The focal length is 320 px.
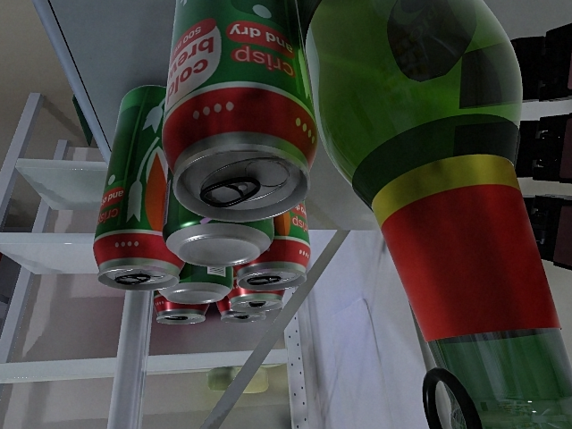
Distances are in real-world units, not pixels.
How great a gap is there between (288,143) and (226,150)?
0.92 inches

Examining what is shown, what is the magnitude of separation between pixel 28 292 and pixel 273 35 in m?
1.886

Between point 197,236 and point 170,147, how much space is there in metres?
0.060

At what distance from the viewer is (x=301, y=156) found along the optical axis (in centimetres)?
12.2

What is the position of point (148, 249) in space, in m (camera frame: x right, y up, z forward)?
(-0.090, -0.023, 0.205)

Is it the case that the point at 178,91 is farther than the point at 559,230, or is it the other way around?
the point at 559,230

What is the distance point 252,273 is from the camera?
23.0cm

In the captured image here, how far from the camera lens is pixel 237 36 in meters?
0.122

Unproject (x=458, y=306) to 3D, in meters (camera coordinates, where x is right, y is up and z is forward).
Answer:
(0.042, -0.023, 0.084)

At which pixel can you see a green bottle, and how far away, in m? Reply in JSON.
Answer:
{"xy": [458, 137], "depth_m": 0.093}

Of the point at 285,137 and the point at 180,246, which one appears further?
the point at 180,246

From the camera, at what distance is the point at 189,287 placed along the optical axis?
0.836ft

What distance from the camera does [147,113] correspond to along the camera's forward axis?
0.819ft

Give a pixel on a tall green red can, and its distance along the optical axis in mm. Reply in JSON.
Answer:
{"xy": [265, 134], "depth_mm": 111}

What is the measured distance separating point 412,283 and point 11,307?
190.4 cm

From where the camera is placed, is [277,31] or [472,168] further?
[277,31]

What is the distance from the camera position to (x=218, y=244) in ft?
0.643

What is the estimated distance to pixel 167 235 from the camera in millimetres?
174

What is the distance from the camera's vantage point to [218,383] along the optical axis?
1.161 metres
